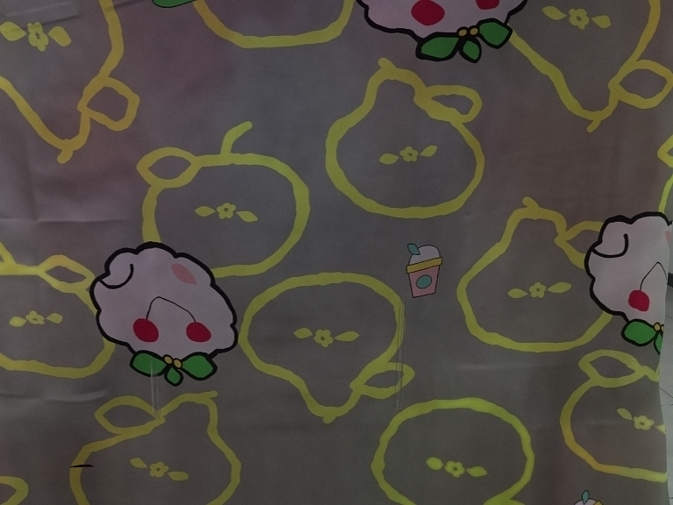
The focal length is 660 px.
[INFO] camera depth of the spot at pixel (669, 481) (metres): 2.11
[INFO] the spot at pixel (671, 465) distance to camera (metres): 2.21
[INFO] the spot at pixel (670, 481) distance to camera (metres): 2.11
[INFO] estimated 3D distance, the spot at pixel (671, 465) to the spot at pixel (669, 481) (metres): 0.11
